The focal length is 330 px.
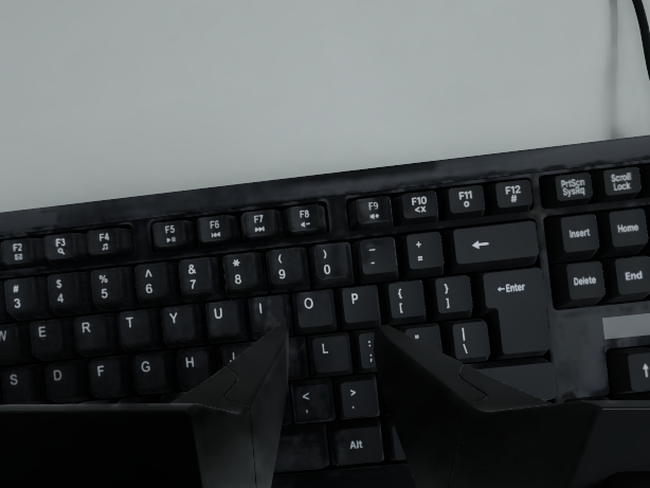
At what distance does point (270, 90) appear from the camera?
7.14 inches

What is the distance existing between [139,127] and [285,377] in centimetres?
15.5

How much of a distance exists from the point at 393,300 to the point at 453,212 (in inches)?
1.72

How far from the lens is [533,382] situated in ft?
0.436

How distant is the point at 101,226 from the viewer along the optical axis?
139 millimetres

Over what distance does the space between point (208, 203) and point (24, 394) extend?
113 millimetres

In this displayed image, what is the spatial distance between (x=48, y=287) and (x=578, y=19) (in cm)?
28.4

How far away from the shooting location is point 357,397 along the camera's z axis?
12.8 cm

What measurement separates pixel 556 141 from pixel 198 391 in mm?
198

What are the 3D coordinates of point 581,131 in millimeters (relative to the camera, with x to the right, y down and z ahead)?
(122, -50, 184)

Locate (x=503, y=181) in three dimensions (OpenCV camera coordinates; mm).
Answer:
(74, -23, 154)

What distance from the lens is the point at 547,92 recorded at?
0.614ft

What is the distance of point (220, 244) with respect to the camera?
0.139m

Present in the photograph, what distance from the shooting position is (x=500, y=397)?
59 mm

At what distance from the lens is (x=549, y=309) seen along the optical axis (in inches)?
5.66

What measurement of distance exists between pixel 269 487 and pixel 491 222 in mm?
131

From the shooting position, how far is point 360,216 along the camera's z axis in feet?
0.463

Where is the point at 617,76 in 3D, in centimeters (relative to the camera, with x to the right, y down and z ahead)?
(14.0, -7.7, 19.0)
